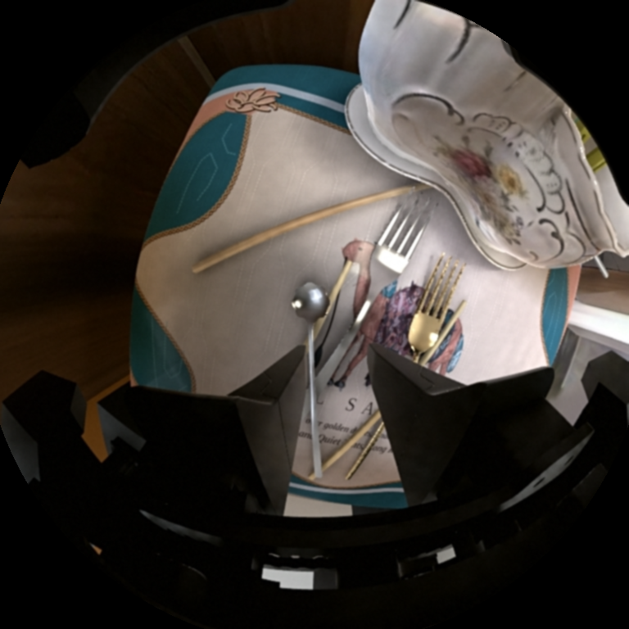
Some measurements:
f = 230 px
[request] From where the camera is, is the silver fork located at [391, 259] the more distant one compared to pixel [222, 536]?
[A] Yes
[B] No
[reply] [A]
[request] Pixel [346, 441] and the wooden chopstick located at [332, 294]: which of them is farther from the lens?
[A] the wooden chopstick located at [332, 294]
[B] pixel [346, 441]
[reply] [B]
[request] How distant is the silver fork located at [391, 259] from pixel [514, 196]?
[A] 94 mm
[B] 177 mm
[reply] [A]
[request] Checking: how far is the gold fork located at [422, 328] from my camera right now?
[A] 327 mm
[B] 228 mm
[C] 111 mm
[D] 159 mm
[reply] [D]
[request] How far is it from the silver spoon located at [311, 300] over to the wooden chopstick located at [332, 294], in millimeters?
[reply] 15 mm.
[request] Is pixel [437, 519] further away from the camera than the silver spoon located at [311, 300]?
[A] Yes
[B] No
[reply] [B]
